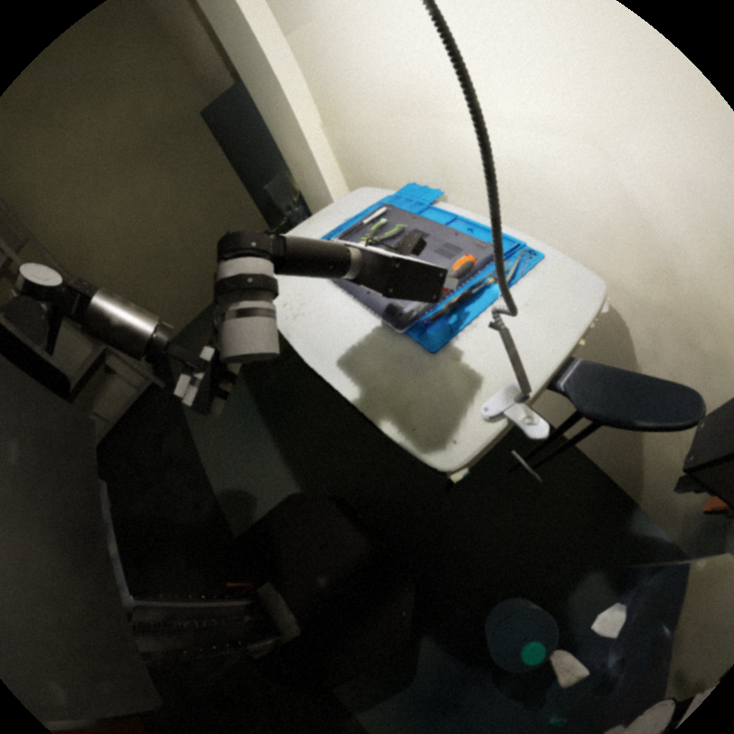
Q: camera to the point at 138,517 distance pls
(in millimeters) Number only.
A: 1324
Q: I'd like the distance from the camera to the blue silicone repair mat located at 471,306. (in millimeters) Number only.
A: 493
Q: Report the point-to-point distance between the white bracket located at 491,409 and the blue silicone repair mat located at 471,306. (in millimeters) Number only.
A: 187
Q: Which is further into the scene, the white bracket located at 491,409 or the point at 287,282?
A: point at 287,282
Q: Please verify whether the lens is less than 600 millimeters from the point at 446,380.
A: Yes
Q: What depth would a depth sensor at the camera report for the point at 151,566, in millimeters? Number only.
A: 1135
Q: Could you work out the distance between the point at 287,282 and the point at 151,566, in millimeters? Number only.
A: 1566
